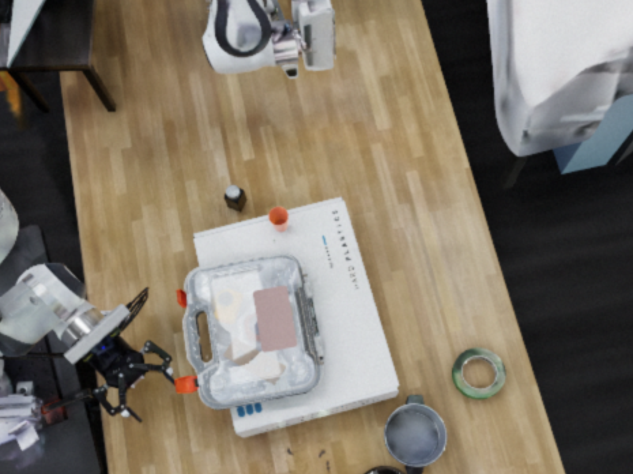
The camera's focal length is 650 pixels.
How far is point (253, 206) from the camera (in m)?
1.497
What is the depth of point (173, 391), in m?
1.389
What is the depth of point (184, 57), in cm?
160.6
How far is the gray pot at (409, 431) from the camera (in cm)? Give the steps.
True span ≈ 12.7 cm
Opposite edges: (393, 411), (436, 460)
Span in pixels = √((436 - 393)² + (460 - 411)²) = 65 px
Depth = focal length · true span / span in pixels = 650 · 12.7 / 65 = 127.0 cm
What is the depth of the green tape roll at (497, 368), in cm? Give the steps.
True span ≈ 11.0 cm
Opposite edges: (460, 392), (496, 355)
Span in pixels = √((496 - 460)² + (392 - 355)²) = 52 px
Depth = focal length · true span / span in pixels = 650 · 11.0 / 52 = 137.5 cm
